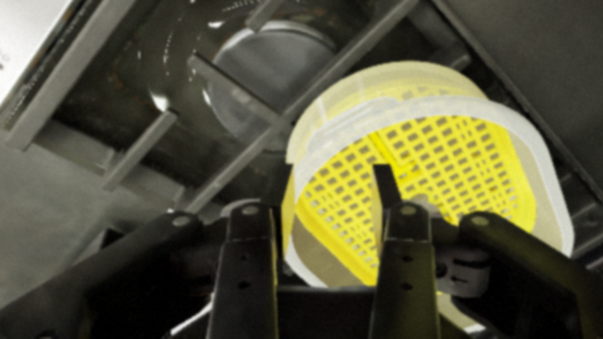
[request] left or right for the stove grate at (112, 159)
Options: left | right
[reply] left
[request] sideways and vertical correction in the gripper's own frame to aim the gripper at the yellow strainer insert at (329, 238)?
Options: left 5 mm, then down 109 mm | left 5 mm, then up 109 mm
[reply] left 5 mm, then down 109 mm
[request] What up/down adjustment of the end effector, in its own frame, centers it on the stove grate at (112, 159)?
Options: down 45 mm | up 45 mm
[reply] down 45 mm
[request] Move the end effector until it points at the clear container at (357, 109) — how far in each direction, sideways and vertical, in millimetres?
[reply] right 12 mm, then up 16 mm
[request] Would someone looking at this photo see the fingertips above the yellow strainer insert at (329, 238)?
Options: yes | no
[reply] yes
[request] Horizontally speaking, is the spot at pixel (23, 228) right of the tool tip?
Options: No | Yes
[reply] No
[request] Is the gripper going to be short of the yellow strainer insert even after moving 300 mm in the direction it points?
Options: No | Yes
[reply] No
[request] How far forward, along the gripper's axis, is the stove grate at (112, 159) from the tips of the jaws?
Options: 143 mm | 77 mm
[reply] 143 mm
